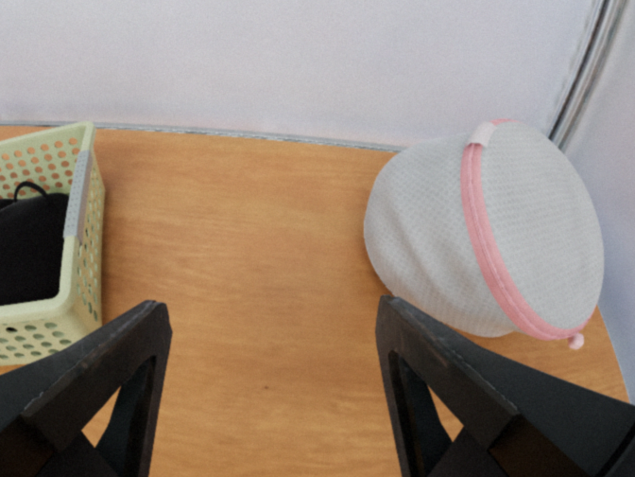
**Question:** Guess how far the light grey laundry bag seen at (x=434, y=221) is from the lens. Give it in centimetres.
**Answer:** About 22.1 centimetres.

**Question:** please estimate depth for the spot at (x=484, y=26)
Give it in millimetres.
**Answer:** The spot at (x=484, y=26) sits about 335 millimetres away.

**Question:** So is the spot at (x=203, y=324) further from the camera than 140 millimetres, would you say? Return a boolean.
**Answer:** True

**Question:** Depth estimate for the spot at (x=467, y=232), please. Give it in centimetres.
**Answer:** Approximately 20.2 centimetres.

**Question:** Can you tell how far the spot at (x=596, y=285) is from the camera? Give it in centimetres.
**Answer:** About 21.2 centimetres from the camera.

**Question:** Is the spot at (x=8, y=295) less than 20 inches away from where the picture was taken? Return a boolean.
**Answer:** True

